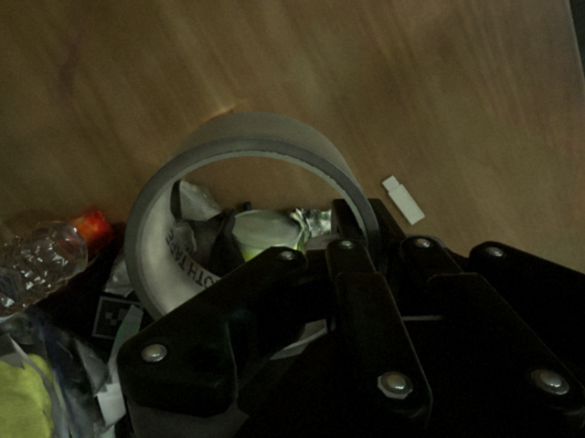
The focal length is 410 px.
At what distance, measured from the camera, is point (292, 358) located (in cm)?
37.8

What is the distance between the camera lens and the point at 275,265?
11.2 centimetres

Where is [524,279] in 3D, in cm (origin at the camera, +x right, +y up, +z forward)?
(6.0, -1.6, 11.0)

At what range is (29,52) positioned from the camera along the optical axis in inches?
13.45

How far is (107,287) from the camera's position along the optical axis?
0.393 metres

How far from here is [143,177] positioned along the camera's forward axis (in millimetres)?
392

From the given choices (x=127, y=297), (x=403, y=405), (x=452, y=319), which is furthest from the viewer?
(x=127, y=297)

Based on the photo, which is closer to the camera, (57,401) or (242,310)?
(242,310)

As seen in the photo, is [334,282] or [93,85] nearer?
[334,282]

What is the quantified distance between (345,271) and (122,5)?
1.068ft

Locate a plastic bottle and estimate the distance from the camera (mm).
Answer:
[29, 260], 356 mm

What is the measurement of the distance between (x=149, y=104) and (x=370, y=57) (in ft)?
0.641

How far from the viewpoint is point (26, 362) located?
429 millimetres

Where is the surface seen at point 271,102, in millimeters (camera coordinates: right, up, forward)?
(-18, 102, 363)

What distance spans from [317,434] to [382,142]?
339 millimetres

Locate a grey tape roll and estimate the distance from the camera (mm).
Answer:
[170, 278], 162 mm

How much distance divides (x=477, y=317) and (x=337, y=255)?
4.0cm

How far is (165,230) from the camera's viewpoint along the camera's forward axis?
17.1cm

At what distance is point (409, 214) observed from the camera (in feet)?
1.340
